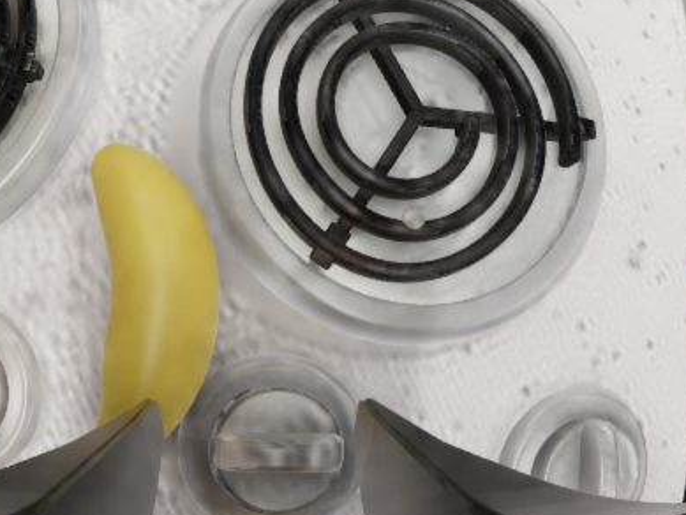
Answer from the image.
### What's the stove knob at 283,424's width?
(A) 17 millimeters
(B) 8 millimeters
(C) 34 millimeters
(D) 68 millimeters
C

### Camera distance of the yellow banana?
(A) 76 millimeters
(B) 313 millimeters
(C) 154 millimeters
C

